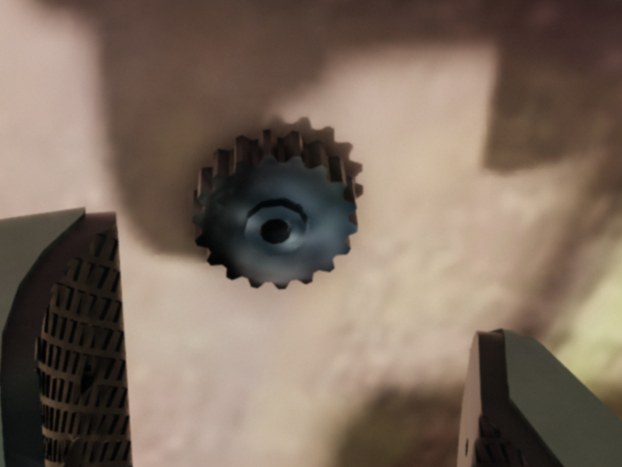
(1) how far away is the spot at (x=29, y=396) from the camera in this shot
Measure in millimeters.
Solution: ~73 mm
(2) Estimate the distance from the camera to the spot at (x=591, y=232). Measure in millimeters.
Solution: ~156 mm
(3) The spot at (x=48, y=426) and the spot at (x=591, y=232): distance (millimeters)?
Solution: ~97 mm
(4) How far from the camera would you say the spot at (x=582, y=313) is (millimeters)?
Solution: ~165 mm
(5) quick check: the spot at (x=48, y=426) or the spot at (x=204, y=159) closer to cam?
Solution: the spot at (x=48, y=426)
